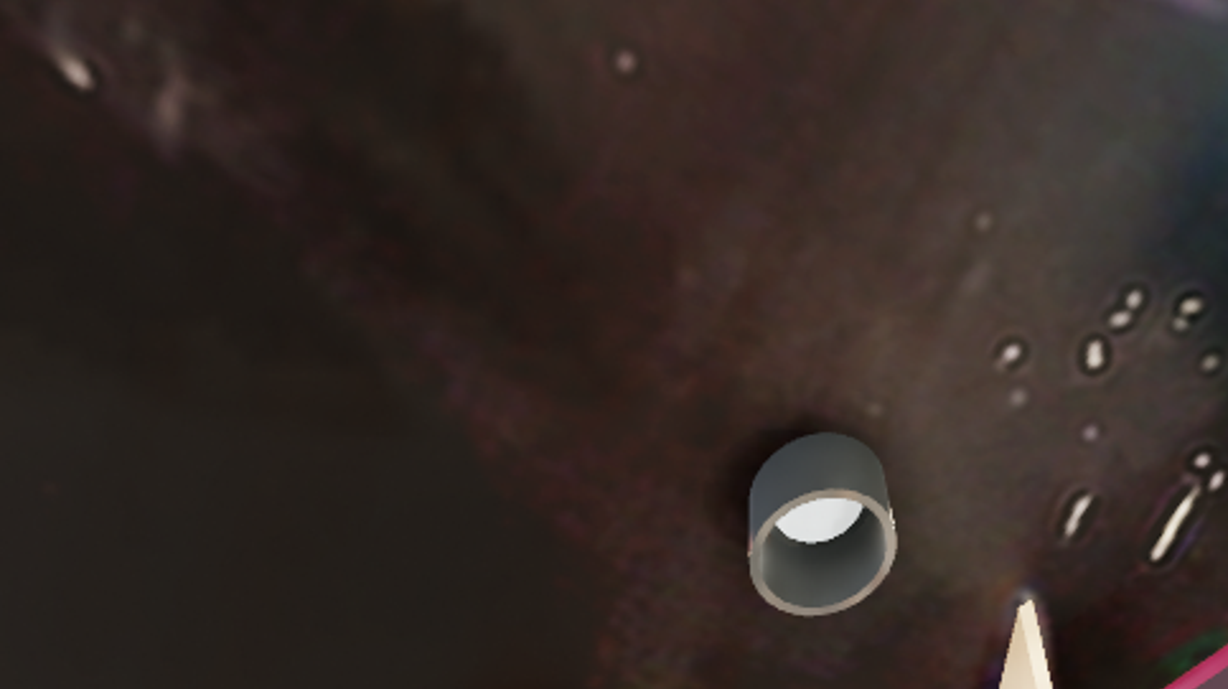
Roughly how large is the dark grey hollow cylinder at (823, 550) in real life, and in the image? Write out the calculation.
True size: about 3.0 cm
Edge pixels: (823, 432), (823, 615)
Size in pixels = 615 - 432 = 183 px
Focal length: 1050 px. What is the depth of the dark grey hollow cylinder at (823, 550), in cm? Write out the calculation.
Distance = focal length * true size / size in pixels = 1050 * 3.0 / 183 = 17.2 cm
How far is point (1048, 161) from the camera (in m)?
0.163
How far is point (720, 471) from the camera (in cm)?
17.6
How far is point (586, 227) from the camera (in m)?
0.154
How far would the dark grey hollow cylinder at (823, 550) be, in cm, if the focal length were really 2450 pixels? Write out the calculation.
Distance = focal length * true size / size in pixels = 2450 * 3.0 / 183 = 40.2 cm
